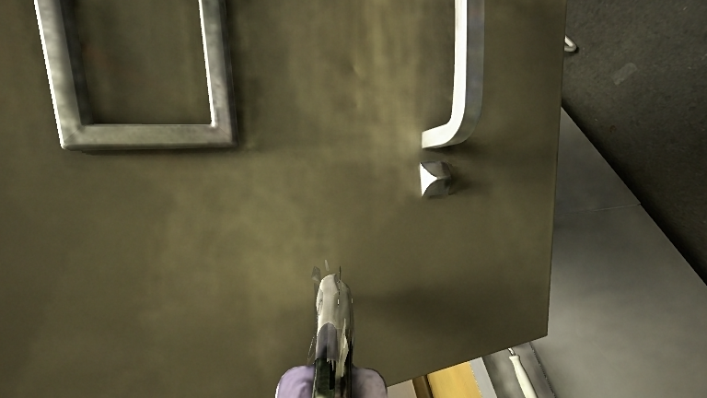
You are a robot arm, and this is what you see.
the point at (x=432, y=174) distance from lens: 12.9 centimeters
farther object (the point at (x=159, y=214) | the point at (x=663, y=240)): the point at (x=663, y=240)
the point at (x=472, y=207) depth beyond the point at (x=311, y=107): 3.2 centimeters
